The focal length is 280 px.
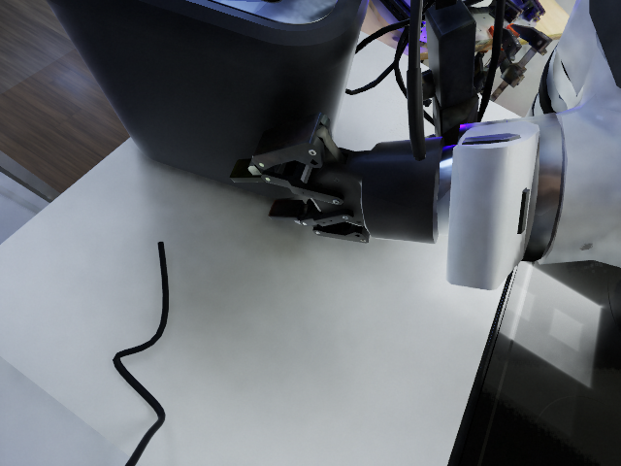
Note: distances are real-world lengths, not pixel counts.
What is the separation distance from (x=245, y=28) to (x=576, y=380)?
0.46 meters

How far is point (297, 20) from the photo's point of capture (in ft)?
0.57

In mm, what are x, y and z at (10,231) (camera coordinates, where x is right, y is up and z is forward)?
(-616, 3, 575)

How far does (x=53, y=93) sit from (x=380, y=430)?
2007mm

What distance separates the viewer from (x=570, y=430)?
0.28 meters

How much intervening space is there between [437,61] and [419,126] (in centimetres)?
8.7

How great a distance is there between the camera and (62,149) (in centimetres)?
131.8

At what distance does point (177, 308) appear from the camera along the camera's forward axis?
0.28m

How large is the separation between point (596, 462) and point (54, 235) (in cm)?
59.3

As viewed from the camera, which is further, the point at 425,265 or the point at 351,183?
the point at 425,265

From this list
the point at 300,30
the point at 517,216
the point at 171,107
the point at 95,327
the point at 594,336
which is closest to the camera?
the point at 517,216

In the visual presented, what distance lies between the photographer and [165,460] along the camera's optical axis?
0.24 m

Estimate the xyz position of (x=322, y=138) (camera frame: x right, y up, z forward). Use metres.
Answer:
(0.008, 0.060, 0.178)

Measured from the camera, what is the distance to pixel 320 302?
301 millimetres

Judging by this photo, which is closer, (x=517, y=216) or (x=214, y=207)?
(x=517, y=216)

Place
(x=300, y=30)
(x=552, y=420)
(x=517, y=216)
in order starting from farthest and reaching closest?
1. (x=552, y=420)
2. (x=300, y=30)
3. (x=517, y=216)

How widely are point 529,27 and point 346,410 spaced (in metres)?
0.90

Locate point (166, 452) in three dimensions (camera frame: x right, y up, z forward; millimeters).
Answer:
(-122, -187, 238)

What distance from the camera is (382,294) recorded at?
313 mm

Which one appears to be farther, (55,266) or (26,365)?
(55,266)

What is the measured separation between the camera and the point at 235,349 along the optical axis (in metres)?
0.27

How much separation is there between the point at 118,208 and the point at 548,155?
372 mm

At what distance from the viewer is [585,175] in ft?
0.42
